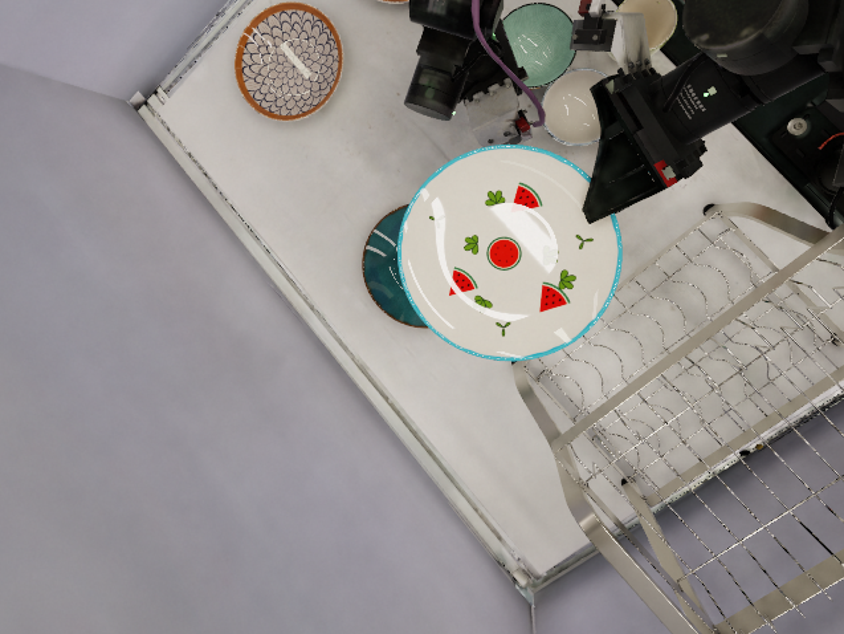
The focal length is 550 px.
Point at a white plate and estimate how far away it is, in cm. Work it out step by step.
Pixel: (494, 224)
Endpoints: (397, 252), (622, 252)
Apparent span = 622 - 397 = 225 px
Real span ≈ 20.8 cm
Distance from the camera = focal length × real span / apparent span = 550 × 20.8 / 225 = 50.8 cm
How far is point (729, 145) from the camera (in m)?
0.843
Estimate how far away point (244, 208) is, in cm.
105.0
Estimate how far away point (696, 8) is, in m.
0.343
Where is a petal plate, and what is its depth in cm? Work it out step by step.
Pixel: (294, 81)
Endpoints: (289, 1), (289, 121)
Apparent span = 121 - 1 = 120 px
Real span ≈ 20.5 cm
Distance from the camera = focal length × real span / apparent span = 550 × 20.5 / 120 = 94.0 cm
